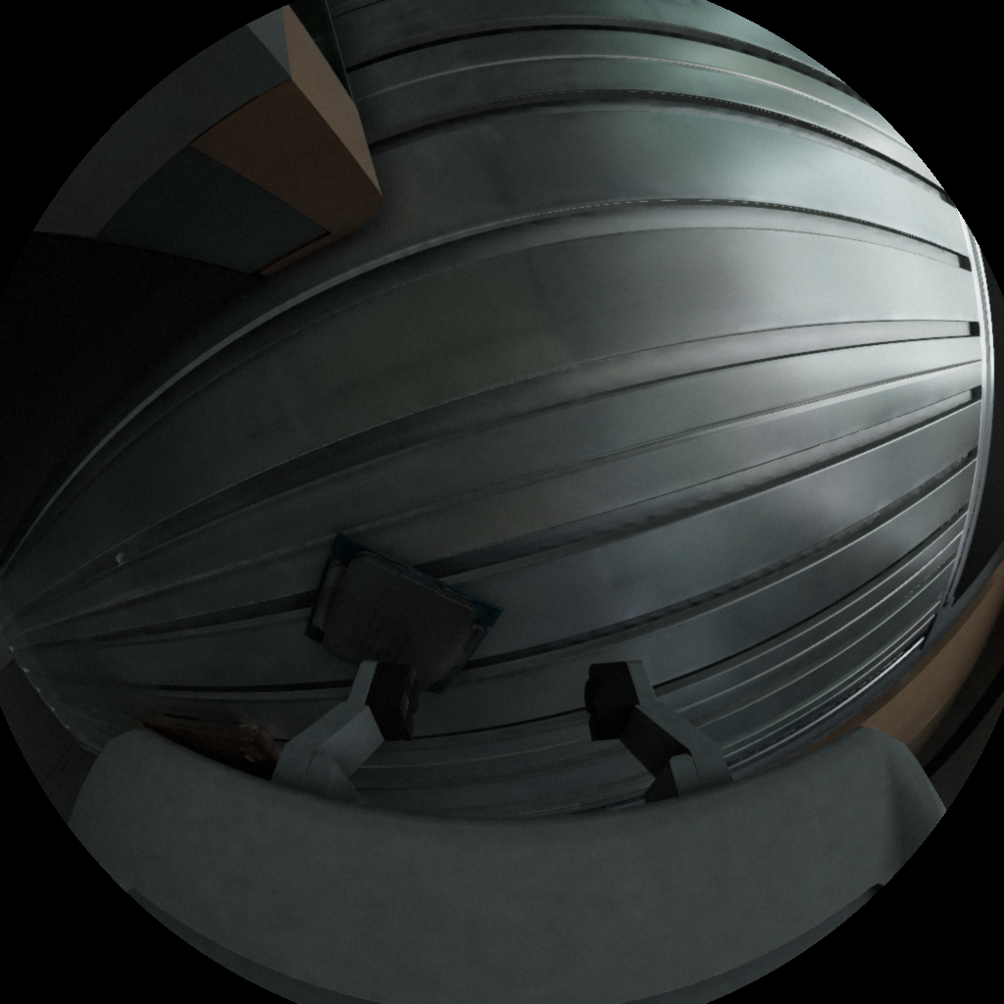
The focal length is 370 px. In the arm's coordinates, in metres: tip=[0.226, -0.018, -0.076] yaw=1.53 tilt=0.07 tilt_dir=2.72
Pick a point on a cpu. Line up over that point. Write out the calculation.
Cpu: at (372, 620)
Where the gripper would land: (500, 645)
Gap right in the picture: about -0.039 m
Gap up in the picture: about 0.013 m
Picture right, in the arm's axes = (cos(yaw), sin(yaw)) = (cos(1.53), sin(1.53)) = (0.041, 0.999)
Picture up, in the arm's axes = (-sin(yaw), cos(yaw)) = (-0.999, 0.041)
Move = gap right * picture right + gap up * picture up = -0.039 * (0.041, 0.999) + 0.013 * (-0.999, 0.041) = (-0.015, -0.038) m
New position = tip + move = (0.226, -0.018) + (-0.015, -0.038) = (0.211, -0.056) m
Length of the move = sqrt((-0.015)^2 + (-0.038)^2) = 0.041 m
Lined up to begin with (within 0.02 m)? 0.041 >= 0.02, so no
